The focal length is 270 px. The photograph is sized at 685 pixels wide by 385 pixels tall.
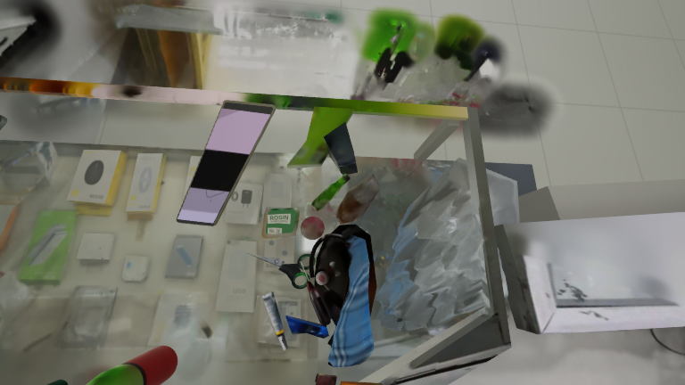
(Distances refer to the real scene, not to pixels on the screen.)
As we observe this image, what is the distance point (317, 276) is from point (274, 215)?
14.1cm

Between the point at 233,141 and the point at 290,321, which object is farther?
the point at 233,141

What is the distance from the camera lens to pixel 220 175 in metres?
0.55

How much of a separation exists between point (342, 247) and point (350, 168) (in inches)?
6.20

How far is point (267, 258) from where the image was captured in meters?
0.52

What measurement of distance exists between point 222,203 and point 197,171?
0.281 ft

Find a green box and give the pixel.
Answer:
(304, 159)

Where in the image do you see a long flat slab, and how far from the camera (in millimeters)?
(244, 118), 588 millimeters

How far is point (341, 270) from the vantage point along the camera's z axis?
0.53 meters

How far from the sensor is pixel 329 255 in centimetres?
53.3

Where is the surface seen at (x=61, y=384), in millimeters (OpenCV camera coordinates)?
(-444, 304, 431)

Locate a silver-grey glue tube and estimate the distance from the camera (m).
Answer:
(278, 331), 0.469 m

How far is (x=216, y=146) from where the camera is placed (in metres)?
0.56

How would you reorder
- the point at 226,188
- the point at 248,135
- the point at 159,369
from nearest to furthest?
1. the point at 159,369
2. the point at 226,188
3. the point at 248,135

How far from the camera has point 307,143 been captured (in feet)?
1.89

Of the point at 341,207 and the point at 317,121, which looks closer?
the point at 341,207

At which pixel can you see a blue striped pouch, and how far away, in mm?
(347,245), 502 mm

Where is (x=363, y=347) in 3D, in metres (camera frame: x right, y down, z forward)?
(0.035, 0.260, 0.457)

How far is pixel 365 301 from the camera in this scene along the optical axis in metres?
0.48

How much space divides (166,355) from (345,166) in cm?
43.9

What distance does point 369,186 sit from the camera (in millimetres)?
570

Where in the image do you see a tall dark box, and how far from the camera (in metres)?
(334,145), 0.492 metres
